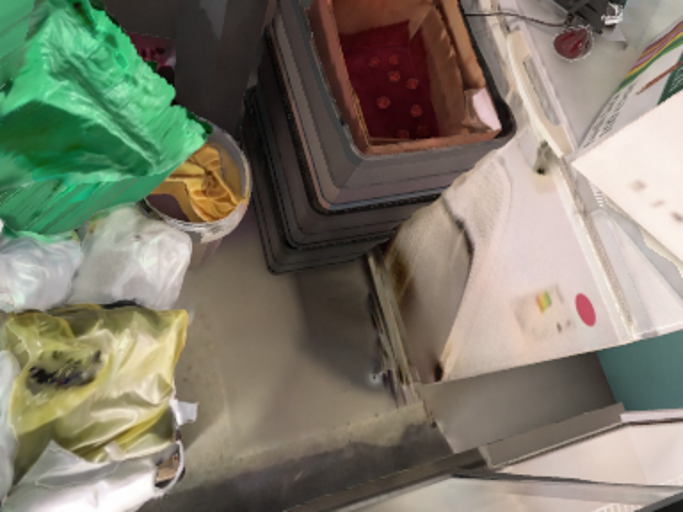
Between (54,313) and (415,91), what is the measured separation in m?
0.979

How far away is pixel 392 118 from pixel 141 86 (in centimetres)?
58.7

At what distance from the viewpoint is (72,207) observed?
102.5 cm

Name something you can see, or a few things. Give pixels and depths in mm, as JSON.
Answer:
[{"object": "yellow plastic bag", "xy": [128, 393], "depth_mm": 1143}, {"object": "dark grey plastic crates", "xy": [356, 184], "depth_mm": 1139}, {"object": "stuffed white plastic bag", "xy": [139, 242], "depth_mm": 1147}, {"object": "white knotted bag", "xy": [11, 274], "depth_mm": 990}]

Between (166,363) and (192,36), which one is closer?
(166,363)

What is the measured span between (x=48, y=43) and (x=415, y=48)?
85.0cm

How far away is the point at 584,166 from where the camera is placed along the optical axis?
103.5 centimetres

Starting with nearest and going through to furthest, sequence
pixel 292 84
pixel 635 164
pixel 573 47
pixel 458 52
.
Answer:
1. pixel 635 164
2. pixel 573 47
3. pixel 458 52
4. pixel 292 84

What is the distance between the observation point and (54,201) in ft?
3.226

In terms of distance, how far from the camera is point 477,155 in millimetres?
1182

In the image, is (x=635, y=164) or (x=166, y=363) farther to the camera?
(x=166, y=363)

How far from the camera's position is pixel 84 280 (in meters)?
1.162

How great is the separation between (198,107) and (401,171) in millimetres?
651

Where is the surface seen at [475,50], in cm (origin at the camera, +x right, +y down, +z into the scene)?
(29.8, -45.9, 120.7)

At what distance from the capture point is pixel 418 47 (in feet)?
4.401

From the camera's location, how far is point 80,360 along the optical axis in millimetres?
1033

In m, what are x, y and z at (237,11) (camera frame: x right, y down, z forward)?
(-0.225, -0.527, 1.130)

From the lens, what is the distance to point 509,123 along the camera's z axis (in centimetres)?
115.3
